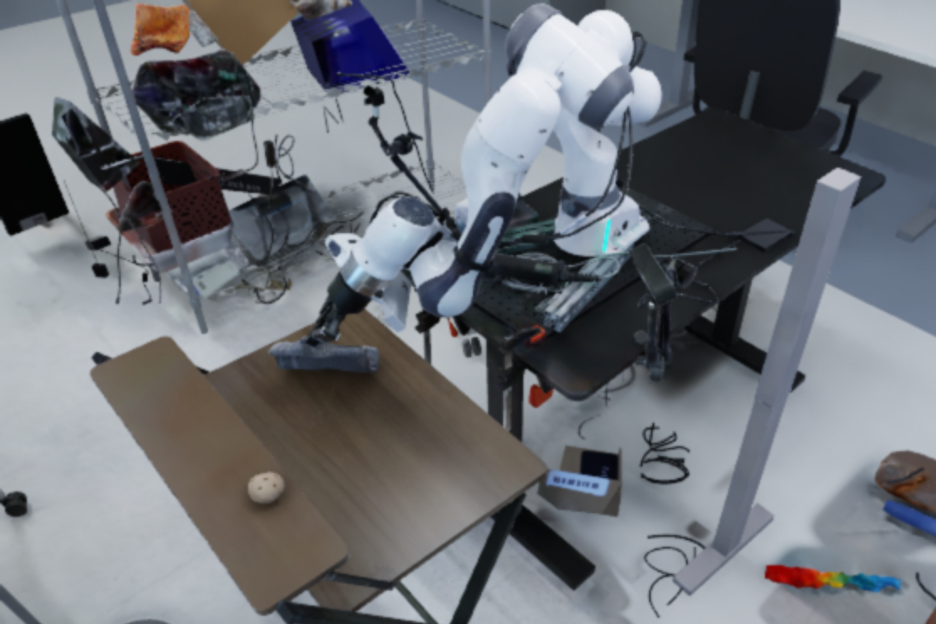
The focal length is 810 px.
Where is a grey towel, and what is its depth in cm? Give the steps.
Location: (368, 358)
Edge pixels: (268, 352), (378, 357)
Apparent span = sqrt((378 - 268)**2 + (357 - 352)**2) = 110 px
Physical span ~ 21.7 cm
Distance from the camera = focal length * physical span / apparent span = 810 * 21.7 / 110 = 159.8 cm
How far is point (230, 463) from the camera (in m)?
1.28
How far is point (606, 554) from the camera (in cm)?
214.3
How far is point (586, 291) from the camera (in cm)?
166.0
